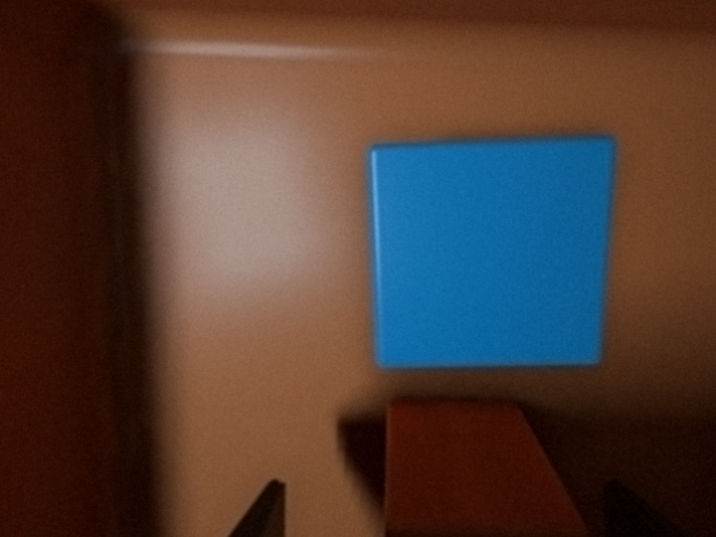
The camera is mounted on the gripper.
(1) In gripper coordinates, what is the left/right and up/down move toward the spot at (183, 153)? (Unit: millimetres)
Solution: It's 54 millimetres to the left and 68 millimetres up.
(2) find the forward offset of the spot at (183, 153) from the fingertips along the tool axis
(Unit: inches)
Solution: 0.3 inches from the fingertips.
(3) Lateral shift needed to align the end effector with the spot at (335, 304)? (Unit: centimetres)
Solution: Estimate: 2.2 centimetres to the left.
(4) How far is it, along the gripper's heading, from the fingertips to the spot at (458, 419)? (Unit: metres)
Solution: That'd be 0.009 metres.
